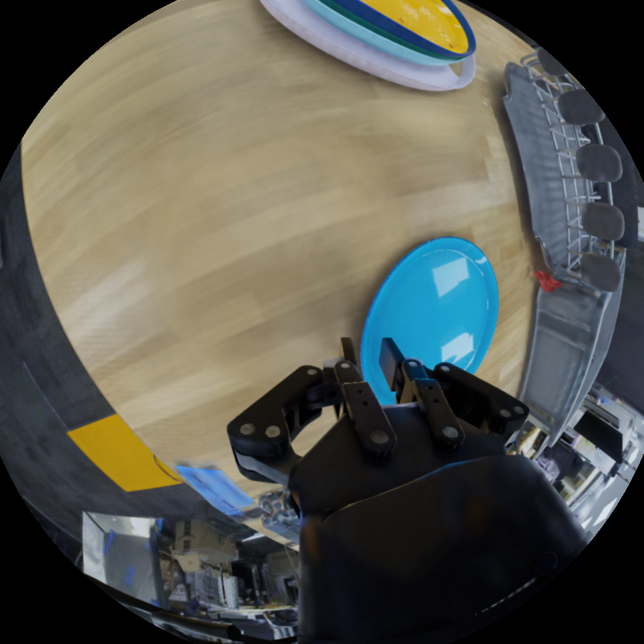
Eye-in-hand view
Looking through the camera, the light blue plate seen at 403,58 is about 10.5 cm away.
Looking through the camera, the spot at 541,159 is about 16.5 cm away.
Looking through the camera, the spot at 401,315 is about 19.2 cm away.
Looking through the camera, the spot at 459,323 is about 21.6 cm away.
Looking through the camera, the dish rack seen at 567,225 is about 16.0 cm away.
